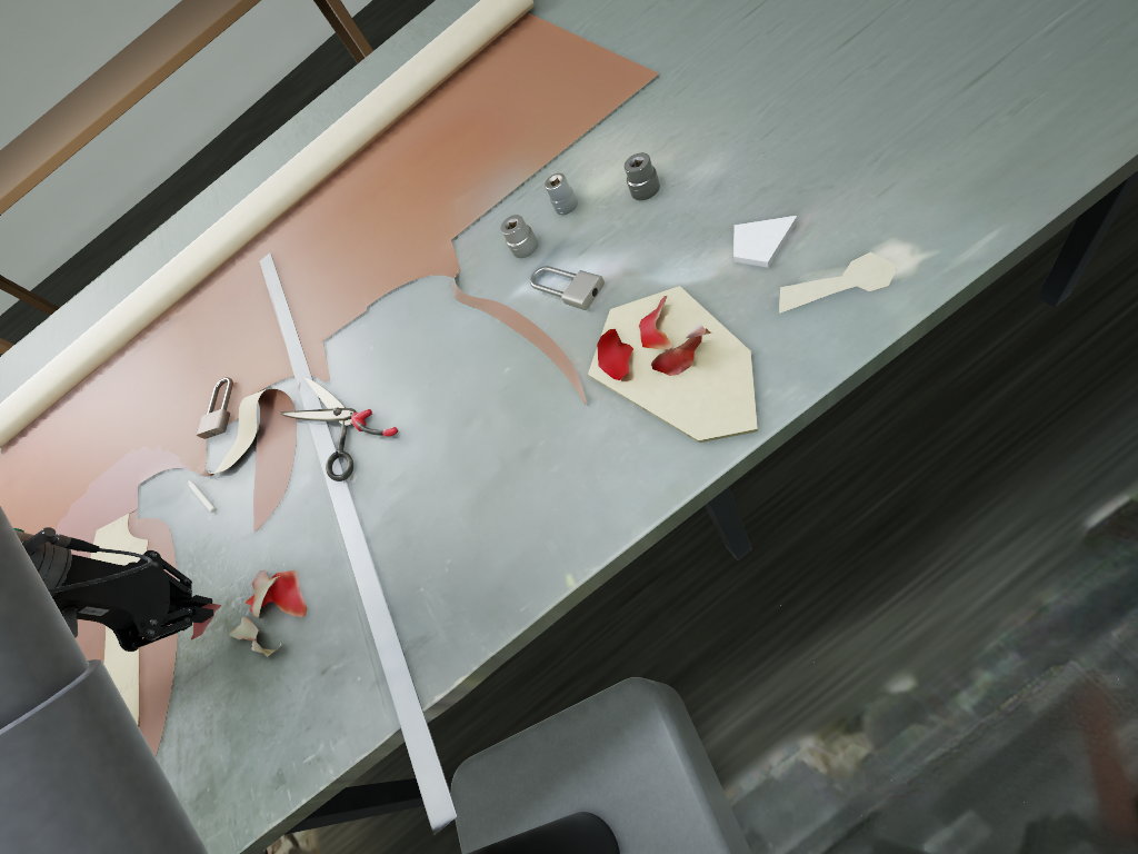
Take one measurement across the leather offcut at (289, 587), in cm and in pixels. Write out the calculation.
Real span ≈ 4.9 cm
Edges: (283, 611), (294, 570)
Span in the image = √((294 − 283)² + (611 − 570)²) = 42 px
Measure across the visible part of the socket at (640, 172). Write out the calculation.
Real span ≈ 5.7 cm
Edges: (635, 154), (647, 198)
Span in the image = √((647 − 635)² + (198 − 154)²) = 46 px
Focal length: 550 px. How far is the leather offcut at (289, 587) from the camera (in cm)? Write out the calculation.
Depth = focal length × real span / span in the image = 550 × 4.9 / 42 = 64.2 cm
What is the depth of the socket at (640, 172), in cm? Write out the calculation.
Depth = focal length × real span / span in the image = 550 × 5.7 / 46 = 68.2 cm
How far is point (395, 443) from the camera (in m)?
0.71
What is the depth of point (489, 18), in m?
1.07
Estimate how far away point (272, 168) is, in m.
1.23
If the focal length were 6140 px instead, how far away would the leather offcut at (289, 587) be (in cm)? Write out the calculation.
Depth = focal length × real span / span in the image = 6140 × 4.9 / 42 = 716.3 cm
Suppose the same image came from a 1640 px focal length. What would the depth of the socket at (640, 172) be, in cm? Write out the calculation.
Depth = focal length × real span / span in the image = 1640 × 5.7 / 46 = 203.2 cm
